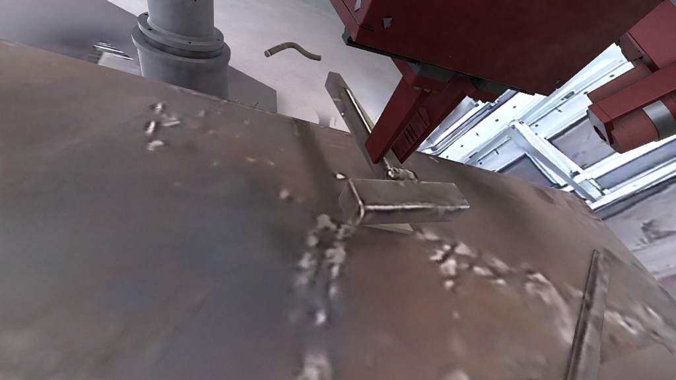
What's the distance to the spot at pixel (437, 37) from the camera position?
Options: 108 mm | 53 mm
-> 108 mm
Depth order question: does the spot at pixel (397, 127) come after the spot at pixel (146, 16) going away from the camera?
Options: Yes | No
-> No
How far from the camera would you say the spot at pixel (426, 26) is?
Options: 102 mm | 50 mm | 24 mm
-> 102 mm
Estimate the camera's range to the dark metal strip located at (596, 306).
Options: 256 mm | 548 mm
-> 256 mm
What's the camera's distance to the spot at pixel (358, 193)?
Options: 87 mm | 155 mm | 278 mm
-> 155 mm
